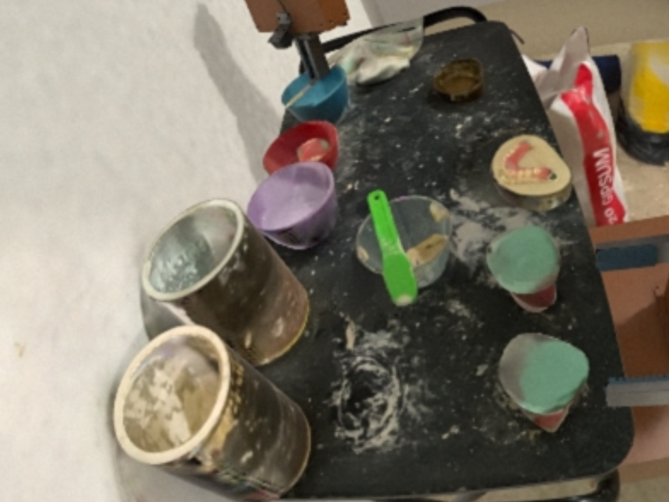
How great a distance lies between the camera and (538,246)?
0.402m

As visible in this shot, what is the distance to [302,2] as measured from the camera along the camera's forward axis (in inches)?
22.80

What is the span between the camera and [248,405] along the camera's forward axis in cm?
35.3

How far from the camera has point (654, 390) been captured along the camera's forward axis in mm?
221

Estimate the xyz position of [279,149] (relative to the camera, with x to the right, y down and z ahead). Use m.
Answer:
(-0.081, -0.150, 0.710)

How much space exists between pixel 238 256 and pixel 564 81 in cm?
91.5

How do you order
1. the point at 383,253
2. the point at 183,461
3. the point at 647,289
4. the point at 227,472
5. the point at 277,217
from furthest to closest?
the point at 647,289
the point at 277,217
the point at 383,253
the point at 227,472
the point at 183,461

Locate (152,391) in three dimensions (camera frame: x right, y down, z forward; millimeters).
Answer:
(-166, 125, 410)

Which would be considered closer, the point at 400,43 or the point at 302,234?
the point at 302,234

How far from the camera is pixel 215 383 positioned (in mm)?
459

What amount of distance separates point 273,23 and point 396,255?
41.0 centimetres

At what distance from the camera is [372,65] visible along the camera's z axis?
0.763m

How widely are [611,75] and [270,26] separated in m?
1.557

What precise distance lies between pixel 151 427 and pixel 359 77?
0.622 metres

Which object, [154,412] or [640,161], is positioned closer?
[154,412]

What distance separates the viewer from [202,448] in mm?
319

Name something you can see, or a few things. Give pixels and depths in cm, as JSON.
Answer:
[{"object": "green-topped cast", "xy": [519, 260], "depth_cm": 40.2}, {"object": "crumpled plastic bag", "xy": [388, 53], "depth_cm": 78.4}, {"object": "tall brown canister", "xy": [202, 383], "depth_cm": 45.0}]

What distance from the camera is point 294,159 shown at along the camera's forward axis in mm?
719
